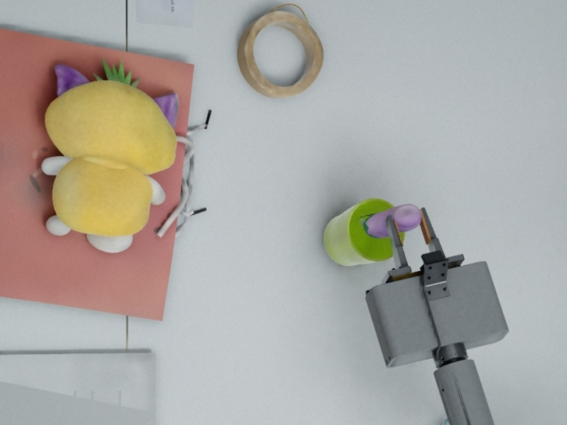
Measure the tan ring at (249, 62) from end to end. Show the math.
Physical span ≈ 10.0 cm
Edge pixels: (258, 19), (302, 92)
Apparent span = √((302 - 258)² + (92 - 19)²) = 85 px
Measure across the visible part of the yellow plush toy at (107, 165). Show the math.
Physical span ≈ 20.7 cm
Edge pixels: (101, 250), (115, 68)
Apparent span = √((115 - 101)² + (250 - 68)²) = 183 px
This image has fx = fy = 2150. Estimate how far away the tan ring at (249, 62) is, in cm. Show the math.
Distance = focal length × physical span / apparent span = 2150 × 10.0 / 85 = 252.9 cm
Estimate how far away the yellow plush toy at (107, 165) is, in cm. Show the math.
Distance = focal length × physical span / apparent span = 2150 × 20.7 / 183 = 243.2 cm
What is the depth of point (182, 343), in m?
2.451
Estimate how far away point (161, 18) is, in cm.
249.8
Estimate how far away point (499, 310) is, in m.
2.356
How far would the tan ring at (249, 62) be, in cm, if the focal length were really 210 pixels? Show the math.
Distance = focal length × physical span / apparent span = 210 × 10.0 / 85 = 24.7 cm
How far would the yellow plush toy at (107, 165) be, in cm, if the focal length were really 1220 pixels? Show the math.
Distance = focal length × physical span / apparent span = 1220 × 20.7 / 183 = 138.0 cm
